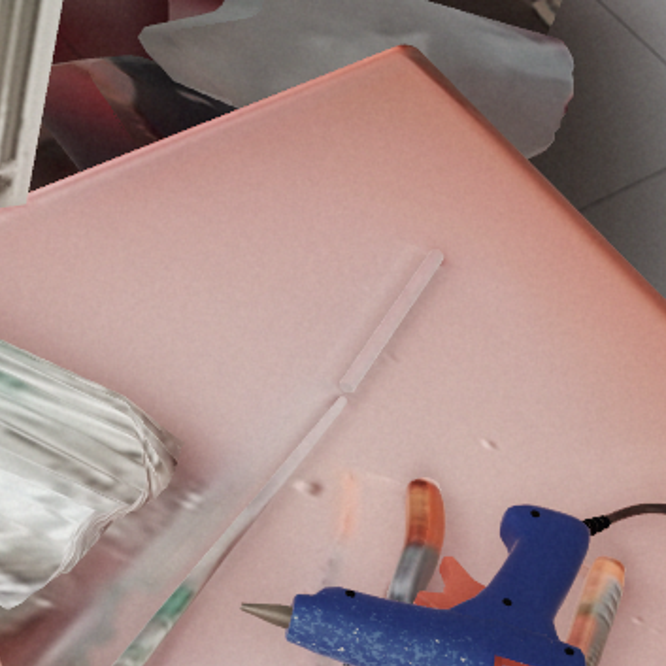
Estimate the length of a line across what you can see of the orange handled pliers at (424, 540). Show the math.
Real size ≈ 1.5 cm
Edge pixels: (404, 537), (443, 544)
Apparent size = √((443 - 404)² + (544 - 537)²) = 40 px
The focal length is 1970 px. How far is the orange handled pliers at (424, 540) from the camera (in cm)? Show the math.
Depth = focal length · real size / apparent size = 1970 · 1.5 / 40 = 73.9 cm
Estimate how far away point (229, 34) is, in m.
1.153
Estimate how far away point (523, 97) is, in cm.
117.9
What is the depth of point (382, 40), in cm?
115.8
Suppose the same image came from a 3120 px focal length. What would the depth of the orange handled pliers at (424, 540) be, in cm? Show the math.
Depth = focal length · real size / apparent size = 3120 · 1.5 / 40 = 117.0 cm
